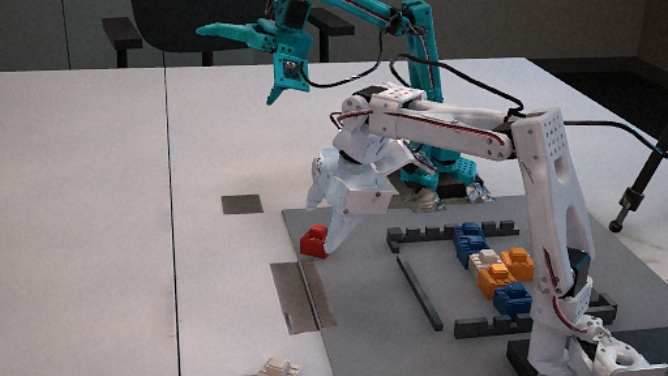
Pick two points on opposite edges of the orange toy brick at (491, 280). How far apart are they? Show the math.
True span ≈ 3.7 cm
Edges: (480, 289), (506, 269)
Span in pixels = sqrt((506 - 480)^2 + (289 - 269)^2) = 33 px
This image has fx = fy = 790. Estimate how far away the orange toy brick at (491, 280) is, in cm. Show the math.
Distance = focal length * true span / span in pixels = 790 * 3.7 / 33 = 88.6 cm
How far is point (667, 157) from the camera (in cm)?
64.6
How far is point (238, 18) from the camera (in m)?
2.40
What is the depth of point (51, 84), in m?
1.50
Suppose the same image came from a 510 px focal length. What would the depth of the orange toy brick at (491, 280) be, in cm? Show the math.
Distance = focal length * true span / span in pixels = 510 * 3.7 / 33 = 57.2 cm
